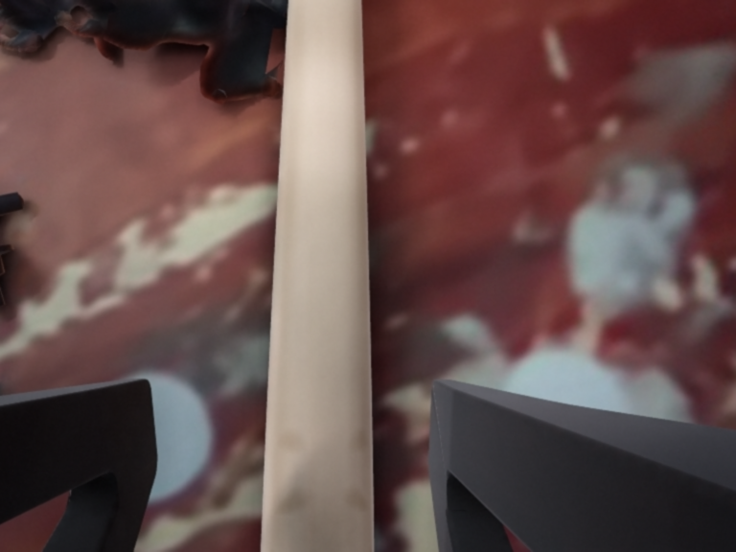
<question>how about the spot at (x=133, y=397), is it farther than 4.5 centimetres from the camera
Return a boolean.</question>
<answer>True</answer>
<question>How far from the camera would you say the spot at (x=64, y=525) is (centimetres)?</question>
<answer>7.0 centimetres.</answer>
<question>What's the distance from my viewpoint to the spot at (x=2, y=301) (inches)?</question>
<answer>The depth is 5.2 inches.</answer>
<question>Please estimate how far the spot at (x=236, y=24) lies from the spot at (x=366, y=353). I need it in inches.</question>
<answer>The distance is about 3.3 inches.</answer>
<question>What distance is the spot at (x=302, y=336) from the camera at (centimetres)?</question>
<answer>I'd estimate 11.3 centimetres.</answer>
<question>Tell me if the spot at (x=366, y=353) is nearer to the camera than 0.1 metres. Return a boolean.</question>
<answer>False</answer>
